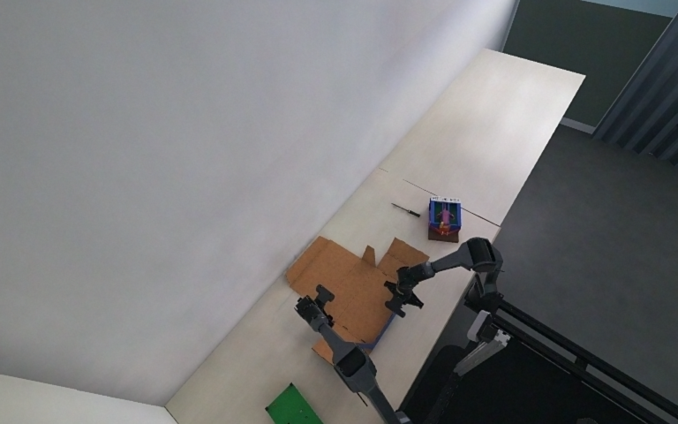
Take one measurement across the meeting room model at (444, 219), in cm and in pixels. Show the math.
Real size ~ 21.6 cm
Opposite edges: (443, 241), (446, 196)
Size in pixels = sqrt((446 - 443)**2 + (241 - 196)**2) = 45 px
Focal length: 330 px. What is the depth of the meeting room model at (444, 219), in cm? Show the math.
Depth = focal length * real size / size in pixels = 330 * 21.6 / 45 = 158.4 cm
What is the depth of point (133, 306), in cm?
88.3
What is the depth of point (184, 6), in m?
0.641
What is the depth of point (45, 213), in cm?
61.0
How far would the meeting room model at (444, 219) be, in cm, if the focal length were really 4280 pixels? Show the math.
Depth = focal length * real size / size in pixels = 4280 * 21.6 / 45 = 2054.4 cm
